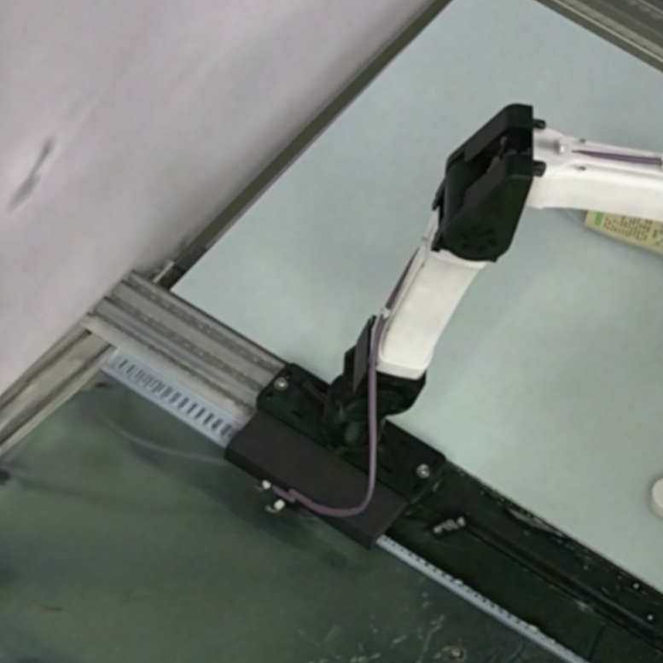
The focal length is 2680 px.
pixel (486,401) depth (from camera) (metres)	2.85
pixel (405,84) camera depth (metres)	3.13
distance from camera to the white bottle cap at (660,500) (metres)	2.78
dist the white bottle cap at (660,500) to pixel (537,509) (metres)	0.13
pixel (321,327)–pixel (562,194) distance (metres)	0.51
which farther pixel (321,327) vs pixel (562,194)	pixel (321,327)
